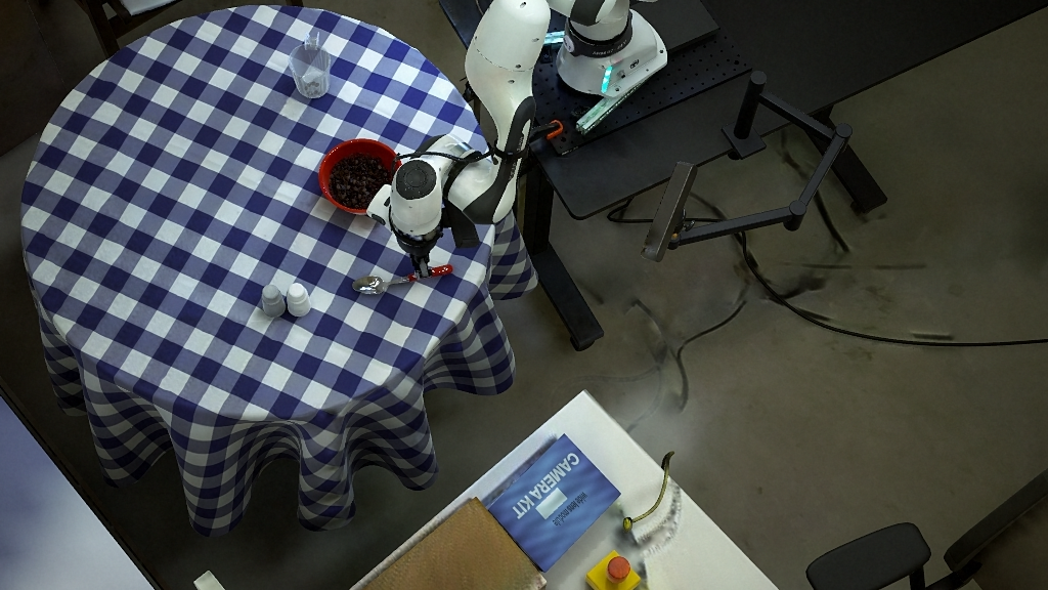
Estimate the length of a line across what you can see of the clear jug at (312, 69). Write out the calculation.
Actual span ≈ 10.9 cm
Opposite edges: (303, 44), (322, 96)
Apparent span = √((322 - 303)² + (96 - 44)²) = 55 px
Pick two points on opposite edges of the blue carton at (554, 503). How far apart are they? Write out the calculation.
Actual span ≈ 14.8 cm
Opposite edges: (524, 472), (583, 533)
Apparent span = √((583 - 524)² + (533 - 472)²) = 85 px
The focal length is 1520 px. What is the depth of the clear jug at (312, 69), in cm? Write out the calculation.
Depth = focal length · actual span / apparent span = 1520 · 10.9 / 55 = 301.2 cm
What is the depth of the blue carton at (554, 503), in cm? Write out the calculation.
Depth = focal length · actual span / apparent span = 1520 · 14.8 / 85 = 264.7 cm
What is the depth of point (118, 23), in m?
3.591
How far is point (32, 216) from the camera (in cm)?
290.9
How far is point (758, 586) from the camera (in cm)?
265.3
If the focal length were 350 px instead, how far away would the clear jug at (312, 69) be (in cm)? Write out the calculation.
Depth = focal length · actual span / apparent span = 350 · 10.9 / 55 = 69.4 cm
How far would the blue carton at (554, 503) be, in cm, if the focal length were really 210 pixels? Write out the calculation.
Depth = focal length · actual span / apparent span = 210 · 14.8 / 85 = 36.6 cm
